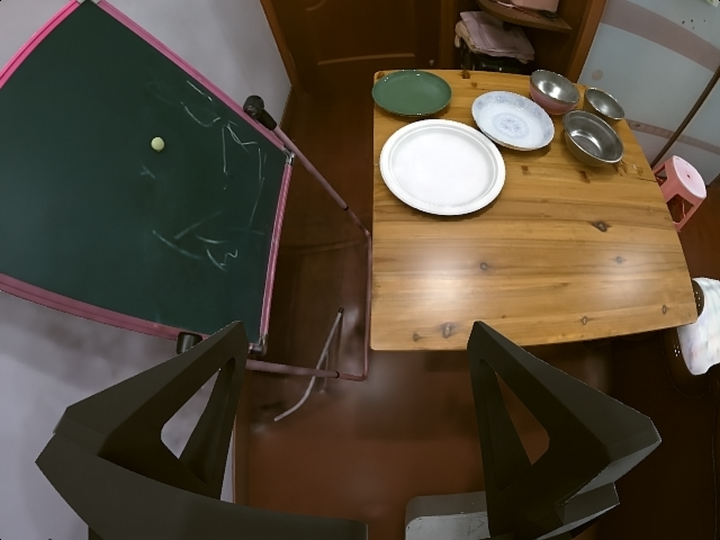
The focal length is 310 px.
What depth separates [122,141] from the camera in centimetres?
37.0

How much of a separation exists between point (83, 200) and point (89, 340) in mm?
311

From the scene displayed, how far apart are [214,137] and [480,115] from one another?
22.12 inches

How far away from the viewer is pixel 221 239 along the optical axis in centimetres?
55.5

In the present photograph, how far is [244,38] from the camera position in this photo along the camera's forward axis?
1009mm

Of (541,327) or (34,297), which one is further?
(541,327)

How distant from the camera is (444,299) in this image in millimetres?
456

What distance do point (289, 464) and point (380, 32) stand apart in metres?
2.04

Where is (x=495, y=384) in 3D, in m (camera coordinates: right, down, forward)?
(0.048, 0.041, 0.098)

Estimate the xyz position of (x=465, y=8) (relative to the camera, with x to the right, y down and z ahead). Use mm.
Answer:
(519, -1291, 1081)

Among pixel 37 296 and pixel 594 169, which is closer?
pixel 37 296

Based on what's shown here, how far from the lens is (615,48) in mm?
623

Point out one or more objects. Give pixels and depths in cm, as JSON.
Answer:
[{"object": "small metal bowl", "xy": [613, 109], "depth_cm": 51.2}, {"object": "green plate", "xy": [413, 83], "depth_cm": 63.6}, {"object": "large white plate", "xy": [468, 182], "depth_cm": 52.3}, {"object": "pink bowl", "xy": [555, 91], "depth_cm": 56.0}, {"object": "large steel bowl", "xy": [591, 142], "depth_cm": 52.4}]

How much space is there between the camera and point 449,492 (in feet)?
2.88

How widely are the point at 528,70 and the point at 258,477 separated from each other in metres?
2.03

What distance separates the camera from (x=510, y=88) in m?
0.61

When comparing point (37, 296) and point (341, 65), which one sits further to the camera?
point (341, 65)

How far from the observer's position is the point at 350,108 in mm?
1599
